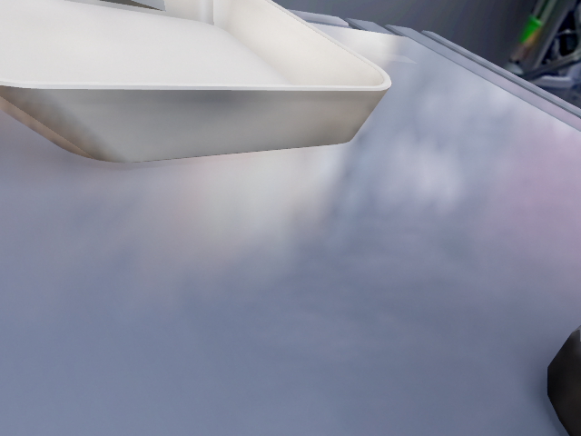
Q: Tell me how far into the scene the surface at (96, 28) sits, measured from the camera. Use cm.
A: 15.7
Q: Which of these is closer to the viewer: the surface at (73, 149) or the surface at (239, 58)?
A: surface at (73, 149)
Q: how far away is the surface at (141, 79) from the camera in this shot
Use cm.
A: 13.6
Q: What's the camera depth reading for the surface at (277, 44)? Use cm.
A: 17.5
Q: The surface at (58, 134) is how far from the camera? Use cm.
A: 9.3
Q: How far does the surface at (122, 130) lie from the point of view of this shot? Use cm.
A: 9.7
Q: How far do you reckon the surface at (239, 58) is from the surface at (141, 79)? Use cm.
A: 4.3
